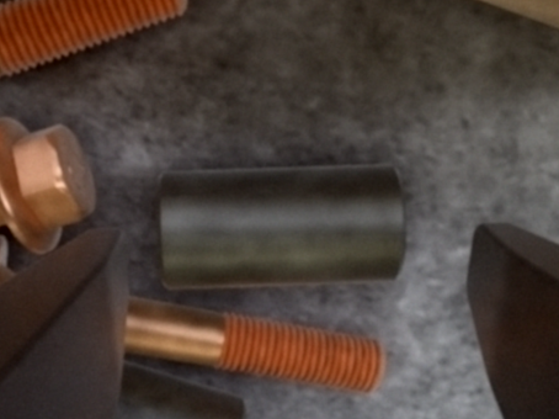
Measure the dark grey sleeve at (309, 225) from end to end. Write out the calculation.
Physical size: about 3.6 cm
Opposite edges: (156, 230), (406, 222)
Apparent size = sqrt((406 - 156)^2 + (230 - 222)^2) = 250 px
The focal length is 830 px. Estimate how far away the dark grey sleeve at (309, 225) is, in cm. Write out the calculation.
Distance = focal length * physical size / apparent size = 830 * 3.6 / 250 = 12.0 cm
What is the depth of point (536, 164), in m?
0.13
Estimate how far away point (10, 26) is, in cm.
11.4
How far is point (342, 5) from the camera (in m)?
0.12
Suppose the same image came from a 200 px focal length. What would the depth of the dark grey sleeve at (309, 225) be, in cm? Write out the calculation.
Distance = focal length * physical size / apparent size = 200 * 3.6 / 250 = 2.9 cm
